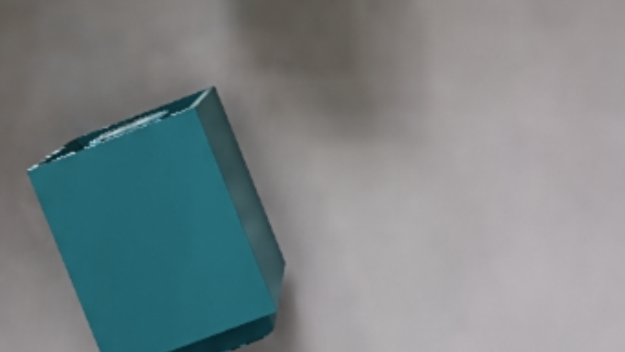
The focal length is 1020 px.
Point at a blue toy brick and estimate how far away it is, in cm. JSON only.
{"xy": [116, 206], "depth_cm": 17.8}
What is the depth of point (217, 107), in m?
0.199
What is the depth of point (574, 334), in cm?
20.4
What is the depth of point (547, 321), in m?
0.205
